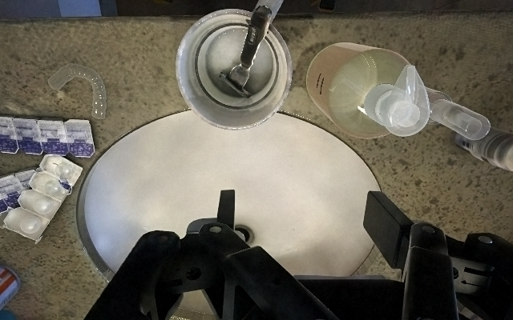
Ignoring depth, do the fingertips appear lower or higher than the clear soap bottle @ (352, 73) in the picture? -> lower
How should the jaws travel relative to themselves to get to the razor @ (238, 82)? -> left by 3.5 cm, up by 5.1 cm, forward by 16.8 cm
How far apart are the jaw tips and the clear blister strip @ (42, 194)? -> 37.3 cm
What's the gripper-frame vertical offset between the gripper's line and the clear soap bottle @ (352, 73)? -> up by 6.4 cm
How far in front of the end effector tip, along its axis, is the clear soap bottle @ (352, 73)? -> 8.3 cm
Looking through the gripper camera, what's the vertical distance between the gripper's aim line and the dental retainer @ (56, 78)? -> up by 5.2 cm
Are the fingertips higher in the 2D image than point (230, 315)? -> yes
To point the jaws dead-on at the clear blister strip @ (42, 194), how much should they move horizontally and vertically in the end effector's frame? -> left by 28.7 cm, down by 9.3 cm
